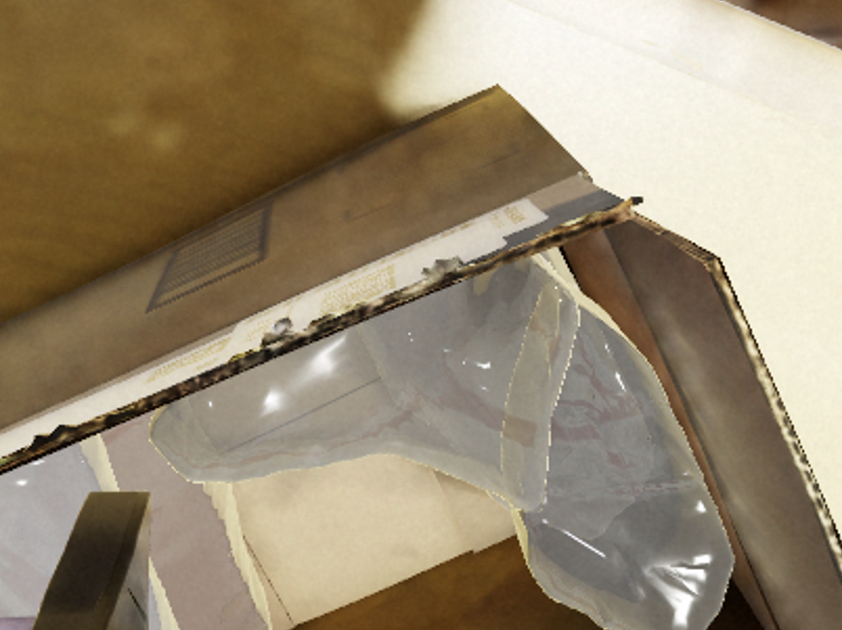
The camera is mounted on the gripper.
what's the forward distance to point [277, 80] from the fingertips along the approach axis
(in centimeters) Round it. 32
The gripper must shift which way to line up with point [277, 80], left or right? left
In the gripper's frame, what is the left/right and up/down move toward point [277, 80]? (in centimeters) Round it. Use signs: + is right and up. [-3, 2]
